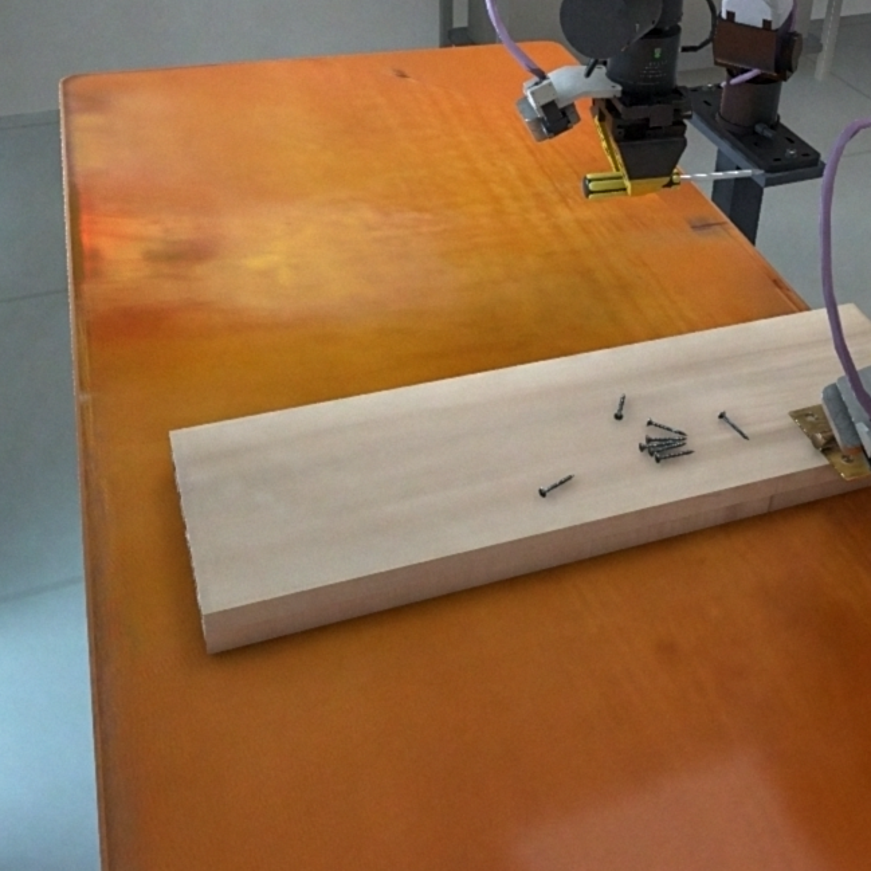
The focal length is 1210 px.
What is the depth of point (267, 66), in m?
1.44
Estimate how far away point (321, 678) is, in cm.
70.9
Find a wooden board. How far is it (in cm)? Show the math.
Position in the image: (314, 477)
Endpoints: (188, 532), (793, 419)
Apparent span = sqrt((793 - 188)**2 + (532 - 419)**2) = 615 px
True span ~ 42.0 cm
Distance = focal length * true span / apparent span = 1210 * 42.0 / 615 = 82.6 cm
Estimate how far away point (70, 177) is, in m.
1.18
